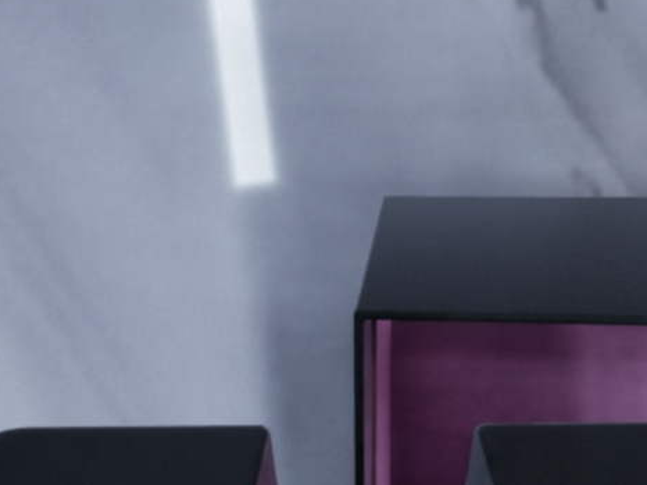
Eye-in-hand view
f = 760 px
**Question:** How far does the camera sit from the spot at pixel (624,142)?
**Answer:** ~21.4 cm

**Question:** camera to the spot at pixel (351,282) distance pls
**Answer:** ~22.0 cm

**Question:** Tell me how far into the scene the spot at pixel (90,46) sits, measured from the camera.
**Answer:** ~20.9 cm

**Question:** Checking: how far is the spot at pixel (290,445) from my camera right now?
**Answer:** ~22.9 cm

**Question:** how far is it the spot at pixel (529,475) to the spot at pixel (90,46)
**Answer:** ~19.2 cm

